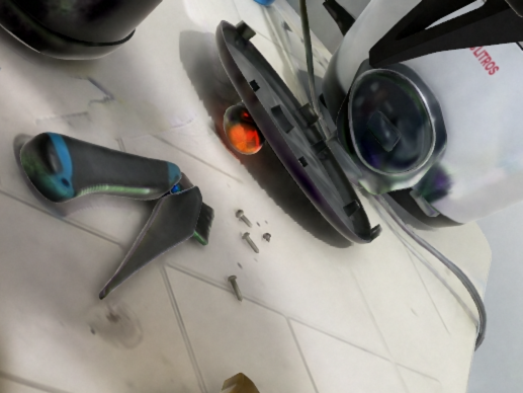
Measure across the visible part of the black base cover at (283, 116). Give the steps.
Actual span ≈ 20.2 cm
Endpoints: (220, 21), (368, 242)
Apparent span = sqrt((368 - 220)^2 + (242 - 21)^2) = 266 px
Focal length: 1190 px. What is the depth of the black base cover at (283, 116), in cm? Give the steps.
Depth = focal length * actual span / apparent span = 1190 * 20.2 / 266 = 90.4 cm
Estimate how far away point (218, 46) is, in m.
0.854
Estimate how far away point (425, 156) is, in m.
0.944
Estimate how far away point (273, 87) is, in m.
0.969
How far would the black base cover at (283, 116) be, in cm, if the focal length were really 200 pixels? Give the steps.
Depth = focal length * actual span / apparent span = 200 * 20.2 / 266 = 15.2 cm
